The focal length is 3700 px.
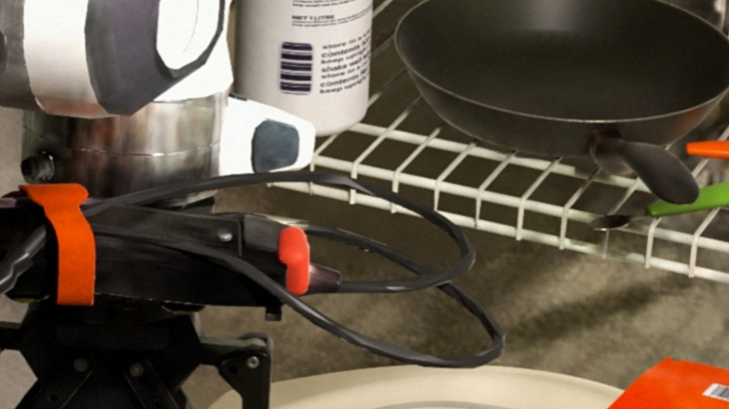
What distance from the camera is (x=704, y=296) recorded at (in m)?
2.420

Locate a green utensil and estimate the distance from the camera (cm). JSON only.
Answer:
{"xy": [711, 200], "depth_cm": 206.3}

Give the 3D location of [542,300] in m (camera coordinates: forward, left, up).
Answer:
(2.466, -0.119, -0.064)

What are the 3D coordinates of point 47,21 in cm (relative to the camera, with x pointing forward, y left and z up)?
(144.6, 12.4, 7.2)

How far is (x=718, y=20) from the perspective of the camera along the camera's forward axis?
92.32 inches

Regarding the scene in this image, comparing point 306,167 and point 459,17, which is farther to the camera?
point 306,167

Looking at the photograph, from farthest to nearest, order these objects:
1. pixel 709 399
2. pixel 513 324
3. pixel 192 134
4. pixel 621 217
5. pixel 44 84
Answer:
1. pixel 513 324
2. pixel 621 217
3. pixel 709 399
4. pixel 192 134
5. pixel 44 84

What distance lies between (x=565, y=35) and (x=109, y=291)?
787mm

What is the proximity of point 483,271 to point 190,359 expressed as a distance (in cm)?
87.3

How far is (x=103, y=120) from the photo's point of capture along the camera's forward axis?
155.1 cm

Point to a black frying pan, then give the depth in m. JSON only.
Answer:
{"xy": [542, 83], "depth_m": 2.212}

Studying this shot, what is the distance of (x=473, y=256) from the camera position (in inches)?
61.92

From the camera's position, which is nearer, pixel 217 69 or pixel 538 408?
pixel 217 69

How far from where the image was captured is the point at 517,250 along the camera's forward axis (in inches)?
96.81

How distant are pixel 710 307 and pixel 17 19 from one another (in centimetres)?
104.7

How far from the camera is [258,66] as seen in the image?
83.30 inches

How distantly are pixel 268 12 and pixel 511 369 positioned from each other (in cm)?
27.9

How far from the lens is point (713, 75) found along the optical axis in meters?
2.190

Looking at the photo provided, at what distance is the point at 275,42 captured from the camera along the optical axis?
2103 millimetres
